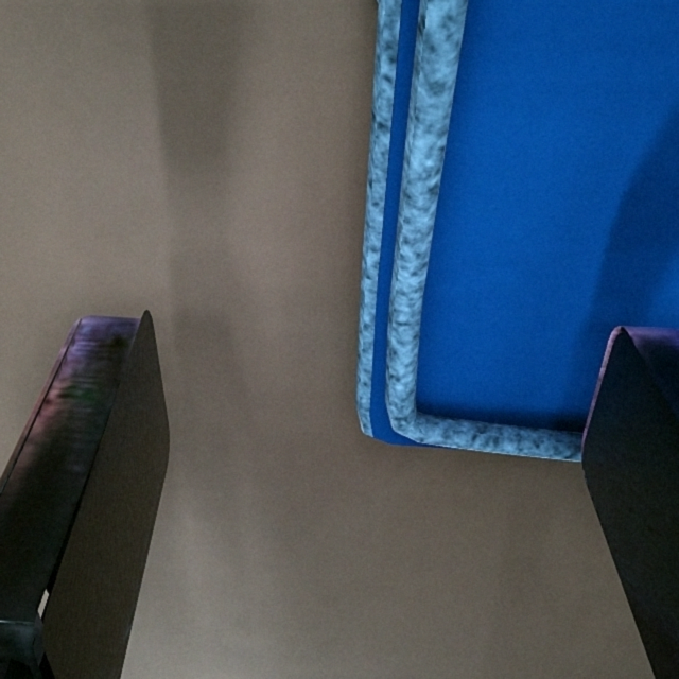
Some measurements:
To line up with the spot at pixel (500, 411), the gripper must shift right.
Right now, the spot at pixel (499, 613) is 88 millimeters from the gripper tips.
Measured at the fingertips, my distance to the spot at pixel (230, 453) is 48 millimeters.
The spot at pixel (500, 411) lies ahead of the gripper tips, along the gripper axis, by 12 millimeters.
